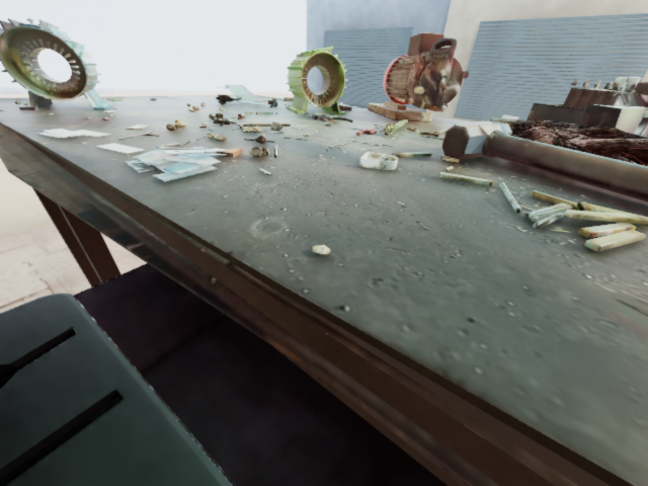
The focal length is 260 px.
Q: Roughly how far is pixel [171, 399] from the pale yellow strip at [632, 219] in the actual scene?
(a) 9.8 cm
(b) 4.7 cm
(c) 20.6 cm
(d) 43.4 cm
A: (d)
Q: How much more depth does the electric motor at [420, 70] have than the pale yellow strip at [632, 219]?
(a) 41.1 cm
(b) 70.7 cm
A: (a)
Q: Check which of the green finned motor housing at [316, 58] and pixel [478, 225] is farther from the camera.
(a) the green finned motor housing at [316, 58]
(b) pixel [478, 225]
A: (a)
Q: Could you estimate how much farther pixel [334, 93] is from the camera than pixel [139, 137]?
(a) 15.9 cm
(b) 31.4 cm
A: (b)
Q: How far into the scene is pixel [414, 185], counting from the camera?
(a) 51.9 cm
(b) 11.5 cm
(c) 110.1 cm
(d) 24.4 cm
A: (d)
